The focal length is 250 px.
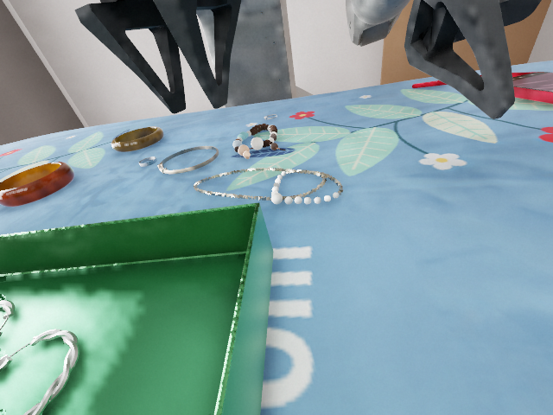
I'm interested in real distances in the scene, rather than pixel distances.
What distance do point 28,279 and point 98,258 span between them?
0.168 ft

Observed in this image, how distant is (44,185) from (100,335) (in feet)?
0.77

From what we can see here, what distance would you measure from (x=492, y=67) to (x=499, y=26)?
0.055 ft

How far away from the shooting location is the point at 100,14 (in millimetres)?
151

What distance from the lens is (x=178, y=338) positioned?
105mm

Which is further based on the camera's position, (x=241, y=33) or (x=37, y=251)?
(x=241, y=33)

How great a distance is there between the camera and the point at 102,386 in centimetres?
9.5

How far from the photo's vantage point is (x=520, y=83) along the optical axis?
279mm

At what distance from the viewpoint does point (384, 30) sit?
53.4 centimetres

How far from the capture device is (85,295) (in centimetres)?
13.5

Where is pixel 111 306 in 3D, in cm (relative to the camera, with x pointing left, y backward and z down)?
(8.4, -12.5, 5.0)

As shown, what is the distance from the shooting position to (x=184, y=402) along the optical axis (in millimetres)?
85

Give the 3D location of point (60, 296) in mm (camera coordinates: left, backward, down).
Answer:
(122, -138, 50)

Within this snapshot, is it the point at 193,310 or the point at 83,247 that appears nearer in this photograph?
the point at 193,310

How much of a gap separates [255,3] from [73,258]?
0.59 metres

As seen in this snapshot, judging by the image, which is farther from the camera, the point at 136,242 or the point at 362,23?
the point at 362,23

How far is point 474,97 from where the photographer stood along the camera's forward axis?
5.13 inches
